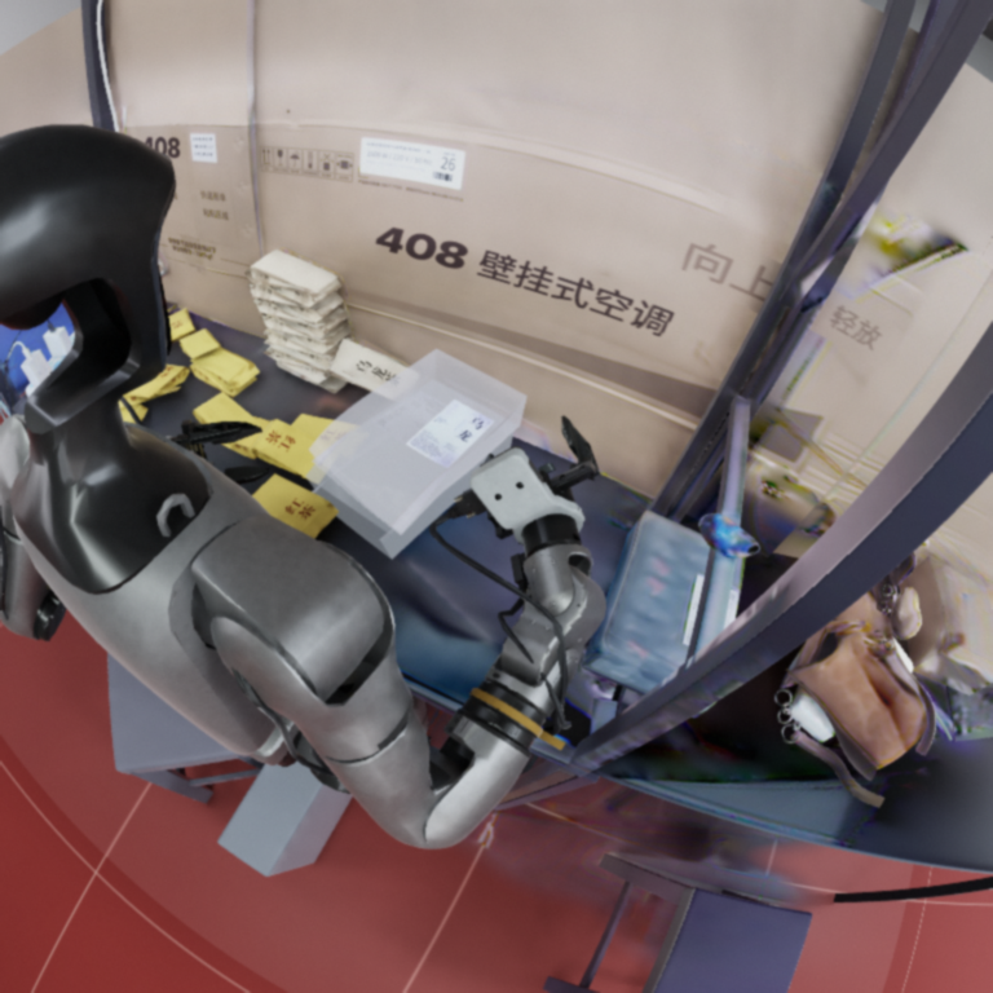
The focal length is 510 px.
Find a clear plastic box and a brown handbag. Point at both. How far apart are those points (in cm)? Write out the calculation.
Clear plastic box: pixel (374, 457), depth: about 54.5 cm
Brown handbag: pixel (891, 710), depth: about 43.8 cm
Offset in the image plane: about 67.6 cm
Depth offset = 54.5 - 43.8 = 10.7 cm
Straight-line distance = sqrt(offset in the image plane^2 + depth offset^2) = sqrt(67.6^2 + 10.7^2) = 68.4 cm
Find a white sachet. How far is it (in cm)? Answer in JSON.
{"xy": [300, 274], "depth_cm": 63.9}
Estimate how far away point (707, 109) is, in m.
0.35
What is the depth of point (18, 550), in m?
0.29
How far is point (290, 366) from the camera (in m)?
0.75
